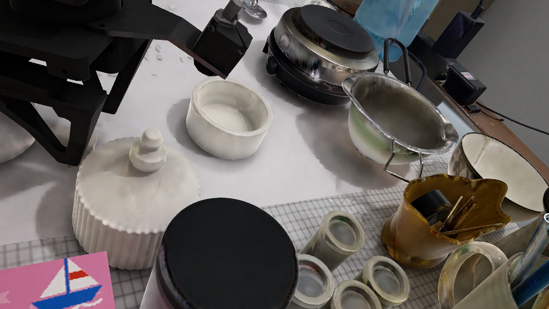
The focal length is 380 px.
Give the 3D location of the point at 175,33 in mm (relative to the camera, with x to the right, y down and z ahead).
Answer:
(-56, -68, 219)

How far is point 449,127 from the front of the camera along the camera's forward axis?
1.395 feet

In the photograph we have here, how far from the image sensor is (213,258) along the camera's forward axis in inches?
7.21

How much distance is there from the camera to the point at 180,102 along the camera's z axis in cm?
37.9

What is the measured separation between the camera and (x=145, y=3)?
23.6 centimetres

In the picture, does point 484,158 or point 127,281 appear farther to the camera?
point 484,158

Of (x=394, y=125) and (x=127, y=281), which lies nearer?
(x=127, y=281)

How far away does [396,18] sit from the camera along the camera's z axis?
0.589m

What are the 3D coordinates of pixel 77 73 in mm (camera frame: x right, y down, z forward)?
(-98, -40, 192)

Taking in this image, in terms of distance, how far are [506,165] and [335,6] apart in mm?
409

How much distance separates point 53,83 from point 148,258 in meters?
0.117

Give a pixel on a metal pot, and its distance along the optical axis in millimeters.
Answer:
(380, 109), 463 millimeters

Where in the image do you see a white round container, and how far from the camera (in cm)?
(231, 124), 37.5 cm

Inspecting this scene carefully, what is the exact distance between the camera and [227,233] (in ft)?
0.642

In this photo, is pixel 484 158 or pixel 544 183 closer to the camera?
pixel 544 183

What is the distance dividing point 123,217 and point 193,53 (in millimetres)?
103

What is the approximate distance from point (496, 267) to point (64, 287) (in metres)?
0.264

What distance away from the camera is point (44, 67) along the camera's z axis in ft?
0.694

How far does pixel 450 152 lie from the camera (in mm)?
516

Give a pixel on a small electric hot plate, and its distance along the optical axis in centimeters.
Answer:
[338,45], 41.9 centimeters
